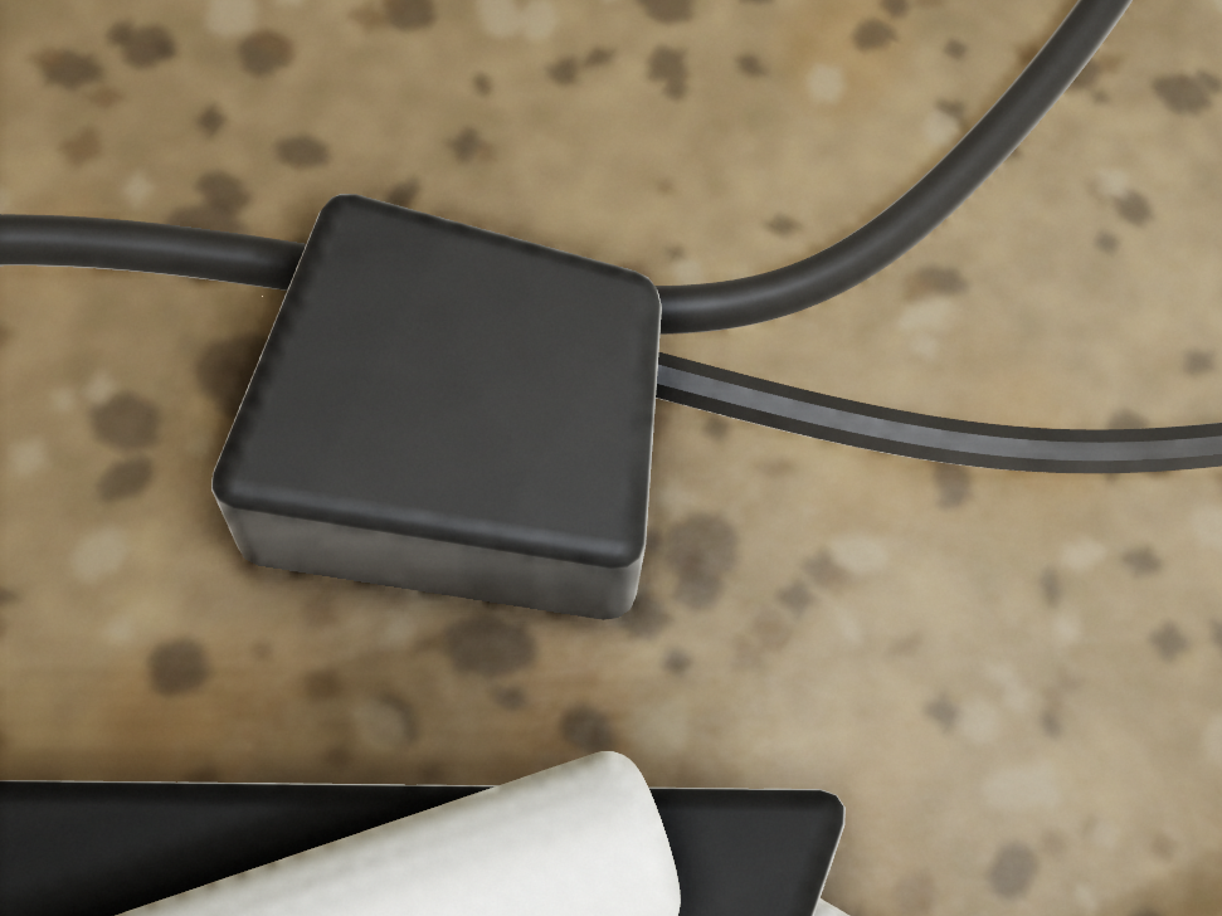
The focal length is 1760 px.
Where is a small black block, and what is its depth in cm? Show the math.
Pixel: (376, 361)
Edges: (254, 371), (653, 434)
Span in pixels = √((653 − 254)² + (434 − 371)²) = 404 px
True span ≈ 4.3 cm
Depth = focal length × true span / span in pixels = 1760 × 4.3 / 404 = 18.7 cm
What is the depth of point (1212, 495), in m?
0.226
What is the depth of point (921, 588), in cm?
21.6
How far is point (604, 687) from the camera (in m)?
0.205
